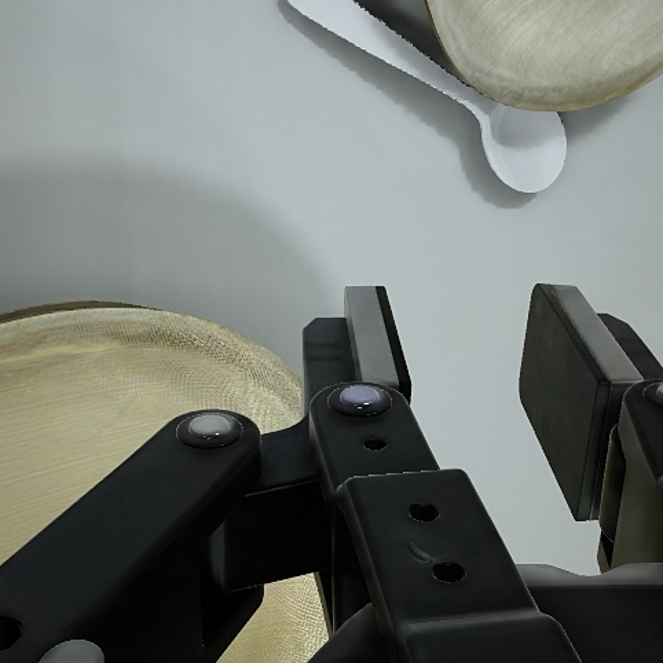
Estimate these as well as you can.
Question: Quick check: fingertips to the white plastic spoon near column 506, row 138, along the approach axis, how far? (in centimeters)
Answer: 25.3 cm.

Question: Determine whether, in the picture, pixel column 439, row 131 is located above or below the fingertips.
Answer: Above.

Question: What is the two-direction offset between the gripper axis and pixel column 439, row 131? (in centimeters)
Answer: 3.4 cm right / 2.3 cm down.

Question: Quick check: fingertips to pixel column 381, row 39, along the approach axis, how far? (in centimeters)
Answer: 19.9 cm.

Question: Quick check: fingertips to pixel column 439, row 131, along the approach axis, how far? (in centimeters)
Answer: 22.9 cm.

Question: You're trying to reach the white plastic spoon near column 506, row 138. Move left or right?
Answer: Right.

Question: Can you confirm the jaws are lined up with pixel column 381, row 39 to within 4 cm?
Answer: Yep.

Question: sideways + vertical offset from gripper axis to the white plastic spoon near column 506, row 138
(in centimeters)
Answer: 6.6 cm right / 3.2 cm down.

